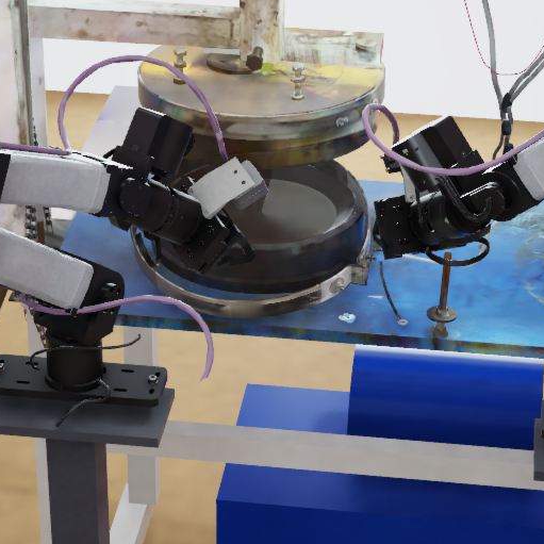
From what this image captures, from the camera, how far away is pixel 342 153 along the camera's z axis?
221.9cm

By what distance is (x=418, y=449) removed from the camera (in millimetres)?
2499

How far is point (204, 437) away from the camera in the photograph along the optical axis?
2521 mm

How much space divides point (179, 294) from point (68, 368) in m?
0.284

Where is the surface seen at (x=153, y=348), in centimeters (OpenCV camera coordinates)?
(-20.2, 13.1, 309.0)

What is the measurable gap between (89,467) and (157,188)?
1.062 ft

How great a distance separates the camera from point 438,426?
108.04 inches

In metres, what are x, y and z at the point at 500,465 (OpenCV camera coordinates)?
(0.313, 0.265, 2.480)

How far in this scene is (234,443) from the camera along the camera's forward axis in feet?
8.267

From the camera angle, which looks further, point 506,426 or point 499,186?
point 506,426

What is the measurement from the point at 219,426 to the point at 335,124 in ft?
1.821

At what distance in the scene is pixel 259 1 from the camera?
2.213 metres

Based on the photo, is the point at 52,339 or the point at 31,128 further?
the point at 31,128

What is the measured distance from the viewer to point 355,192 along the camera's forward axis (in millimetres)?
2374

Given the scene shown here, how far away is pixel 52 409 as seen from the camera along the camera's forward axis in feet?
6.659

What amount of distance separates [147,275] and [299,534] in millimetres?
667

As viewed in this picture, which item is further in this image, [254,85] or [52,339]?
[254,85]
